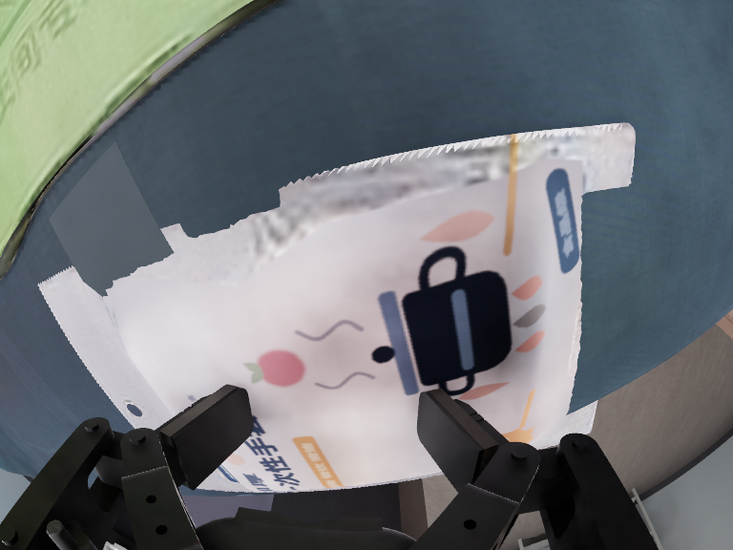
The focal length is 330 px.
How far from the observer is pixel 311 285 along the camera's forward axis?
0.093 m

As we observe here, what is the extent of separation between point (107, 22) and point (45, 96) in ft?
0.126

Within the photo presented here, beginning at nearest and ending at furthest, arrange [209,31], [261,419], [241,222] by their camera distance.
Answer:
[209,31] < [241,222] < [261,419]

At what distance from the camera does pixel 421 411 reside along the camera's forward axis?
10.9 cm

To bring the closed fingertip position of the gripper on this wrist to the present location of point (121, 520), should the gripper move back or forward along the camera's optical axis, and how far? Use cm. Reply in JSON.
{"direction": "forward", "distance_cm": 22.3}

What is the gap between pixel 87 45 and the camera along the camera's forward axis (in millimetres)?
62

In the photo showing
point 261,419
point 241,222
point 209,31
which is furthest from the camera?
point 261,419

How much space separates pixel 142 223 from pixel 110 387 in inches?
4.08

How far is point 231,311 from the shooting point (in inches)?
3.82

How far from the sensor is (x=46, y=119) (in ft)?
0.232

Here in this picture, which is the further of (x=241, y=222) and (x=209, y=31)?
(x=241, y=222)

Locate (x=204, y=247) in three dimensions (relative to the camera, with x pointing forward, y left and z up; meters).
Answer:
(0.098, 0.052, 0.009)

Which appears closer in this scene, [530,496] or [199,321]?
[530,496]

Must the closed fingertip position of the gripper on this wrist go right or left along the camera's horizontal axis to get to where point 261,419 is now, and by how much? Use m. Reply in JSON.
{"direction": "left", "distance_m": 0.029}

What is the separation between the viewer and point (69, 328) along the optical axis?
115 millimetres

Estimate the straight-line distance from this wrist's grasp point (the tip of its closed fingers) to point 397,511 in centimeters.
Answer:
21.2

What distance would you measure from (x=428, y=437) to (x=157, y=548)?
3.55 inches

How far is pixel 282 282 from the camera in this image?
94 millimetres

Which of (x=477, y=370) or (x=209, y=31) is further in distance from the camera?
(x=477, y=370)

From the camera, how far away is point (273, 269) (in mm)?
95

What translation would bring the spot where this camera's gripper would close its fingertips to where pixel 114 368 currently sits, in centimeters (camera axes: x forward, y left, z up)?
(0.2, 11.0, 0.2)

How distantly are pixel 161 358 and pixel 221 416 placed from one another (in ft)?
0.109

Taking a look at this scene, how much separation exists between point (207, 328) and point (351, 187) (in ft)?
0.210

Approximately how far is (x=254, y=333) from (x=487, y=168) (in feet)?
0.275

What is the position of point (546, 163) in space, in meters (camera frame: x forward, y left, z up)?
(0.083, -0.052, 0.032)

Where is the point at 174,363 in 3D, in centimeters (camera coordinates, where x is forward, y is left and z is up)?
(10.5, 7.1, -3.2)

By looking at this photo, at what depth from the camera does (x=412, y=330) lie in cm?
9.8
